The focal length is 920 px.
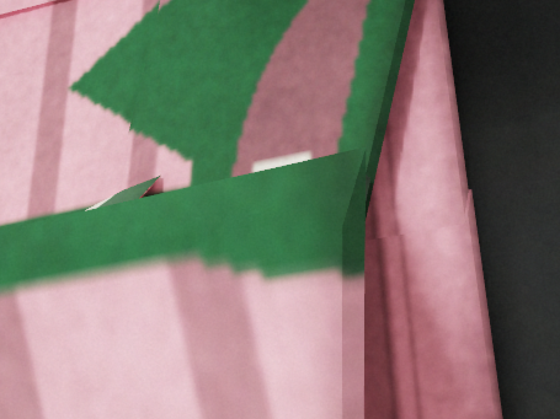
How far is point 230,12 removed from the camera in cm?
20.9

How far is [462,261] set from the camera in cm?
17.8

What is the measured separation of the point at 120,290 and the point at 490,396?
0.10 m

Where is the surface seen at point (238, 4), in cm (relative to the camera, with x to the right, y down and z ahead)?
(-0.9, -4.6, 21.0)

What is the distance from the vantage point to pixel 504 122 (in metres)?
0.19

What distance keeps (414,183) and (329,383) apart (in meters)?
0.12

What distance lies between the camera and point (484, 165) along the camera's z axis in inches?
7.47

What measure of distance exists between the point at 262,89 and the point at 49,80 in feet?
0.19

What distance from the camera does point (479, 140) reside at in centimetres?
19.2

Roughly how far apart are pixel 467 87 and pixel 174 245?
0.13 meters

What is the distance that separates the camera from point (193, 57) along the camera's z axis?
0.21 meters

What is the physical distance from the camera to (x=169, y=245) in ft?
0.27

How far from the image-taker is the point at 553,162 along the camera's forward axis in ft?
0.61

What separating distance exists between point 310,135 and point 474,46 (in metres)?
0.04

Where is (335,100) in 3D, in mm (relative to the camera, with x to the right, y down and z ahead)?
(11, -22, 185)

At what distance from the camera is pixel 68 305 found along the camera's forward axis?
0.09 metres

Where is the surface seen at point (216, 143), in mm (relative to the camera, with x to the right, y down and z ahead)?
(-13, -14, 191)
